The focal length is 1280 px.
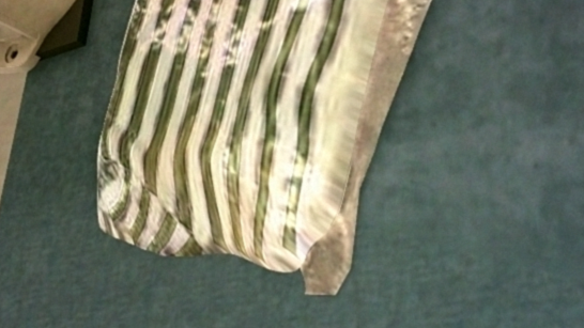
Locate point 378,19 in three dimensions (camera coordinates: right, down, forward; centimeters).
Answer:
(5.1, -8.6, 76.4)

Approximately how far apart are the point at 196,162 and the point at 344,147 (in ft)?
0.362

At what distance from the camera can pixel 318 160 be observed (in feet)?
2.484

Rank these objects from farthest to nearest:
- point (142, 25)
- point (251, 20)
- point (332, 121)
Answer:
1. point (142, 25)
2. point (251, 20)
3. point (332, 121)

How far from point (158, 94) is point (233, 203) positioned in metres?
0.110

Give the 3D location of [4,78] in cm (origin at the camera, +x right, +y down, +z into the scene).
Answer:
(-53.8, -16.0, 238.8)

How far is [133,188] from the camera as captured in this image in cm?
84.8

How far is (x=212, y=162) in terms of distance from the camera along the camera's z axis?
80.2 centimetres

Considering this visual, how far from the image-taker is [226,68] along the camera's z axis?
2.687ft

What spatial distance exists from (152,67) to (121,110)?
3.6cm

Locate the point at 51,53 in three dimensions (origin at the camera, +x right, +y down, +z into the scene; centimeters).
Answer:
(-18.5, -8.5, 98.3)

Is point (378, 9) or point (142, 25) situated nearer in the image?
point (378, 9)

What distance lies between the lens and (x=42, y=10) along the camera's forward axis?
97.4 centimetres

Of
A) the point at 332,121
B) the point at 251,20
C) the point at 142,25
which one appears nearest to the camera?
the point at 332,121

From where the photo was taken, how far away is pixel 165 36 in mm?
863

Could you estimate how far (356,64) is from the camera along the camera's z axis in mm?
762

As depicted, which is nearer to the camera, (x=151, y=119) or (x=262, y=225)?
(x=262, y=225)

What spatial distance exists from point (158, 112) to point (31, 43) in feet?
0.625

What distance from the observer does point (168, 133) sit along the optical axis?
838 millimetres

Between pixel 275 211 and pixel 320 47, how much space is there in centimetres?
10.3

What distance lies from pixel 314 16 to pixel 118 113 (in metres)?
0.165

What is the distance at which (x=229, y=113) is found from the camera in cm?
80.6
